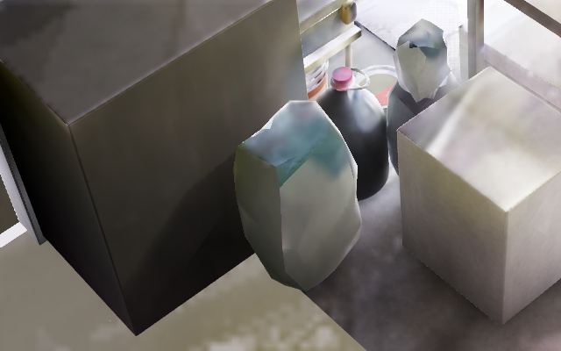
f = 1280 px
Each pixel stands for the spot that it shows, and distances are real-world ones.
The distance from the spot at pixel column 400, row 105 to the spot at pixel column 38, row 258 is 1.29 meters.
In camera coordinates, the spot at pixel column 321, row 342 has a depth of 3.88 meters.
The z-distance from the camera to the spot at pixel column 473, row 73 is 3.97 meters.
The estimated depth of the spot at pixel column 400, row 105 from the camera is 3.95 meters.
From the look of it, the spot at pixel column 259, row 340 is 3.91 meters from the camera.
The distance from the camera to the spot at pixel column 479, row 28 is 3.83 meters.
